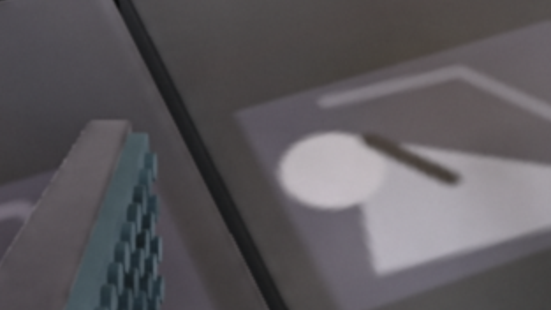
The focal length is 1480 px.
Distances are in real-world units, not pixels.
How long would a straight line from pixel (164, 236) to pixel (407, 122) be?
approx. 1.8 in
Distance of pixel (407, 122) from the lens?
approx. 9.5 in
Determine the distance from pixel (511, 168) to pixel (453, 256).
approx. 0.8 in
Roughly how far is pixel (484, 194) from pixel (368, 173) in the actual scene?
approx. 0.7 in
what depth is pixel (368, 173) at
approx. 9.2 in
